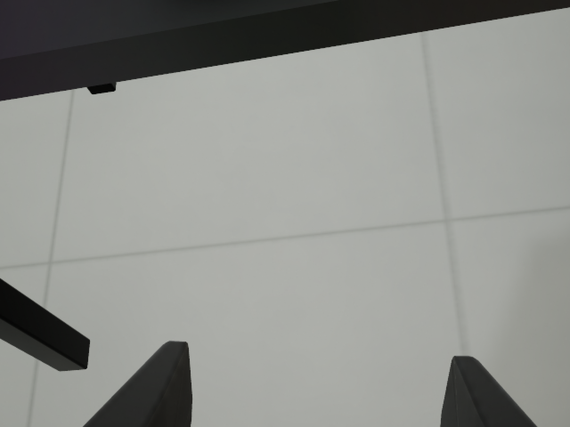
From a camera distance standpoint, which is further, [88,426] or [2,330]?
[2,330]

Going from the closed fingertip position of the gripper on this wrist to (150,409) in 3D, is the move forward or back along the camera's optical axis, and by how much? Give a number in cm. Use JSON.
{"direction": "back", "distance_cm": 2.4}

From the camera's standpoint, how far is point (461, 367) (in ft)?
0.322

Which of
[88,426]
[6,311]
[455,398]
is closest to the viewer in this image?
[88,426]

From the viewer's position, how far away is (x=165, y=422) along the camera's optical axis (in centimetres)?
9.0

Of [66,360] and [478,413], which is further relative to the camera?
[66,360]

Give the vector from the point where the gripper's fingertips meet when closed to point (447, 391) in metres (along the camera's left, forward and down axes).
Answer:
(-0.018, -0.002, 0.001)

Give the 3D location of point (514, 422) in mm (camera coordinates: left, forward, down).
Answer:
(-26, 84, 23)

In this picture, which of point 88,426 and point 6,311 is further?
point 6,311

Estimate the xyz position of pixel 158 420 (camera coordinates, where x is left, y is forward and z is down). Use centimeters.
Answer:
(1.4, 8.7, 2.4)

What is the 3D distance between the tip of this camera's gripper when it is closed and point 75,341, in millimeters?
985

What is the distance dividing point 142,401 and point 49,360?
999 mm

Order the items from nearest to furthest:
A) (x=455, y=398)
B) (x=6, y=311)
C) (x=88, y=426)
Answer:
(x=88, y=426), (x=455, y=398), (x=6, y=311)

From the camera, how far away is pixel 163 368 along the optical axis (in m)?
0.095

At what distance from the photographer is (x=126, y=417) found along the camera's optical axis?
82 millimetres

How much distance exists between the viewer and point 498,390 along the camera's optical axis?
9.2 centimetres

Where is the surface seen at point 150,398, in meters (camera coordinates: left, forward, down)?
(0.015, 0.086, 0.021)

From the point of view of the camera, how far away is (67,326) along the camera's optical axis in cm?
101.8

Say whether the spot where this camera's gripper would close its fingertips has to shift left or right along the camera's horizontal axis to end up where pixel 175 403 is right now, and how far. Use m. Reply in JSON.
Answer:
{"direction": "left", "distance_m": 0.019}

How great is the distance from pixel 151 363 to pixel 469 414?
40mm

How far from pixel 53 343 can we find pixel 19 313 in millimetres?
91

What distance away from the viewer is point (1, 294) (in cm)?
87.0

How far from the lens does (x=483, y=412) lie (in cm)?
8.6

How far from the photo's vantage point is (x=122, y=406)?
0.084 metres
